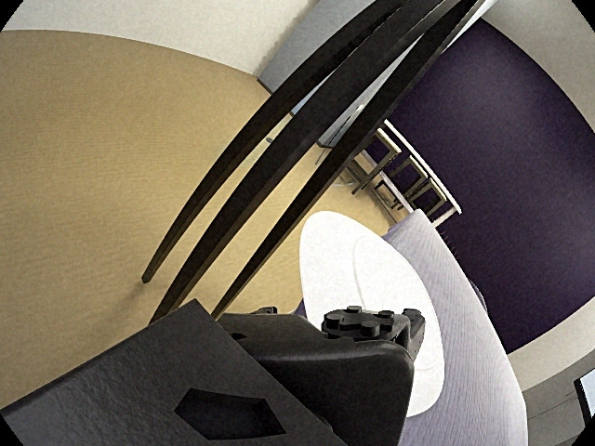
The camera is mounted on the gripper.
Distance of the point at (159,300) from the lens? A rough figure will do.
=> 0.72 metres from the camera.
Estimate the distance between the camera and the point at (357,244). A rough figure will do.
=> That's 0.19 metres.
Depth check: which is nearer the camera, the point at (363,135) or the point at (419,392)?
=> That's the point at (419,392).
